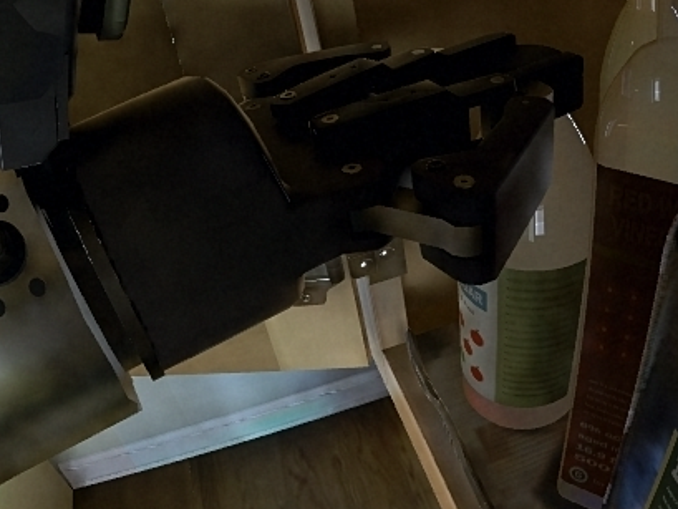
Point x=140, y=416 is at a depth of 78 inches.
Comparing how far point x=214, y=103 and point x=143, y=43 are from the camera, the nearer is point x=214, y=103.
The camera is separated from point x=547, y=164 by 7 inches.
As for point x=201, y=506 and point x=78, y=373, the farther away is point x=201, y=506.
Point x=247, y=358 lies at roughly 15 inches from the camera.
